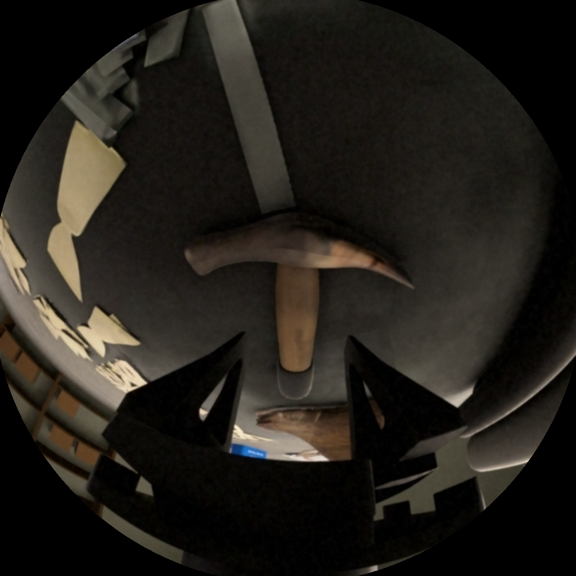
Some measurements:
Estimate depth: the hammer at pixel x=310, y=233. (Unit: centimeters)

8.6cm.

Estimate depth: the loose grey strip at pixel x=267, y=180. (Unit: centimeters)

9.1cm.

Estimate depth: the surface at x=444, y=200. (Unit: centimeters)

8.7cm.

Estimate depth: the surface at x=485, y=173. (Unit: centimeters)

6.9cm.

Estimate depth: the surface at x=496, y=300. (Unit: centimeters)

12.7cm.

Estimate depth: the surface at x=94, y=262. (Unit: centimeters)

13.2cm.

